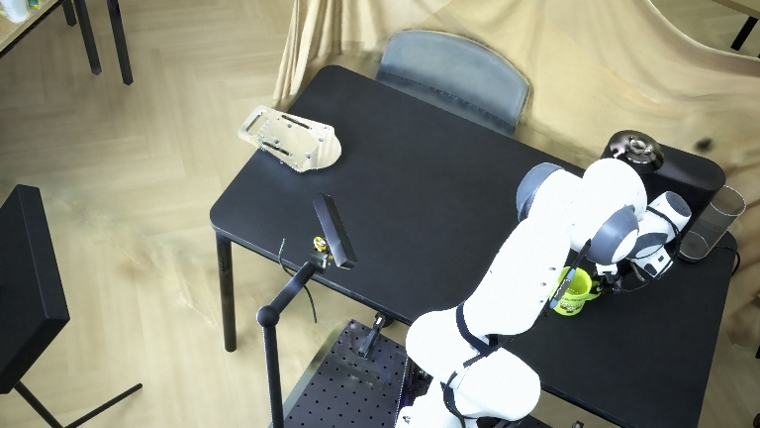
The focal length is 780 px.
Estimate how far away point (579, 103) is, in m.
2.260
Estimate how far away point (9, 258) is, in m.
1.472
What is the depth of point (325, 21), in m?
2.279
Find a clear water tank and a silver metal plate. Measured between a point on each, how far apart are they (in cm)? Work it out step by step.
Clear water tank: at (702, 242), depth ≈ 201.9 cm
Silver metal plate: at (306, 155), depth ≈ 214.4 cm
Difference in the image plane ≈ 105.7 cm
Depth difference = 214.4 − 201.9 = 12.5 cm
Straight-line distance = √(difference in the image plane² + depth difference²) = √(105.7² + 12.5²) = 106.4 cm
